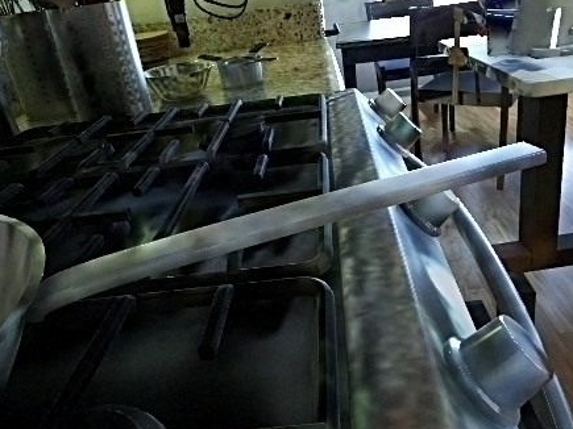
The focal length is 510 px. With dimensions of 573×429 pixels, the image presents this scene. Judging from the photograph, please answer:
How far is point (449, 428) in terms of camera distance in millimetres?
210

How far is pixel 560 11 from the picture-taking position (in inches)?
34.93

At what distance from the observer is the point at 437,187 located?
257 mm

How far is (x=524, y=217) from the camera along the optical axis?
1178mm

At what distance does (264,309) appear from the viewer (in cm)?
32.7

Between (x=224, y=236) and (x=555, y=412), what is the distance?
8.44 inches

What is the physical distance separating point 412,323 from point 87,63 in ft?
2.233

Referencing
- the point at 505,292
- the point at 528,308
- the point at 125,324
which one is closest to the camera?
the point at 125,324

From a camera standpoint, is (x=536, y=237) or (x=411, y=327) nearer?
(x=411, y=327)

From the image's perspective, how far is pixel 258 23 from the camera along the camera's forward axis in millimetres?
1408

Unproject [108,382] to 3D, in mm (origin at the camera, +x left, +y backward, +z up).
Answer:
(96, -293, -91)

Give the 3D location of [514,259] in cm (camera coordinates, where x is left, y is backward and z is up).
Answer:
(-53.8, -117.9, -10.7)

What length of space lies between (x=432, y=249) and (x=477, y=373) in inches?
6.19

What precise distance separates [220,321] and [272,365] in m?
0.036

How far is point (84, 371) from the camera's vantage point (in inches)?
10.29

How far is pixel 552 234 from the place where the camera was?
1.145m

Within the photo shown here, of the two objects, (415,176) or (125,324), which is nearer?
(415,176)

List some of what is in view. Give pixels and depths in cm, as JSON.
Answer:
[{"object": "bowl", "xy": [169, 84], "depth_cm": 89.8}, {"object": "stove knob", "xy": [502, 358], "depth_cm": 23.6}]
